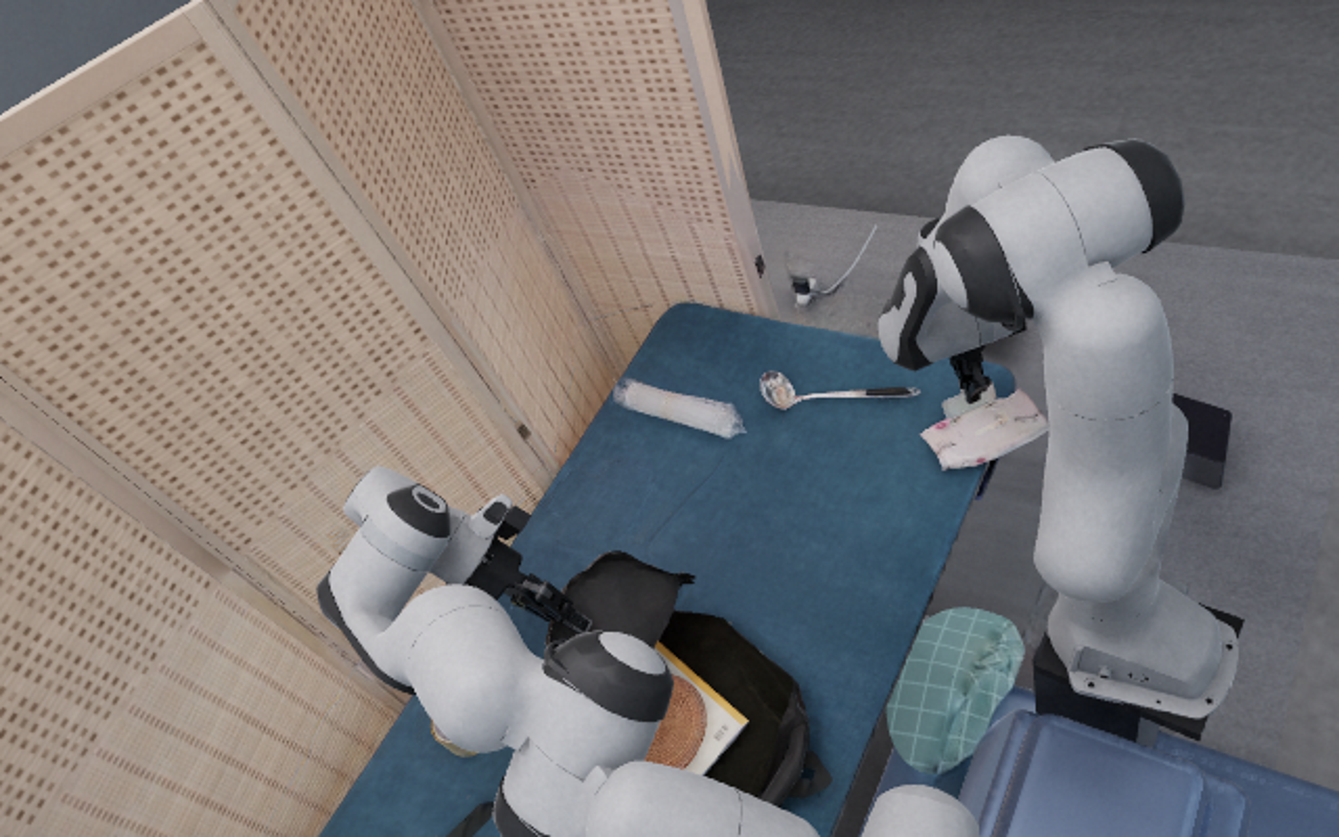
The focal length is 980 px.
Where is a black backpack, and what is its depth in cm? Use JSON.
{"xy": [770, 745], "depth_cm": 133.6}
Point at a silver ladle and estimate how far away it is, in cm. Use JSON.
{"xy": [777, 383], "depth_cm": 174.0}
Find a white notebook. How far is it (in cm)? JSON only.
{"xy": [729, 731], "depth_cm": 136.5}
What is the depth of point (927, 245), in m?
1.096
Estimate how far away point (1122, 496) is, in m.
0.952
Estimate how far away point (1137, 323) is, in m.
0.826
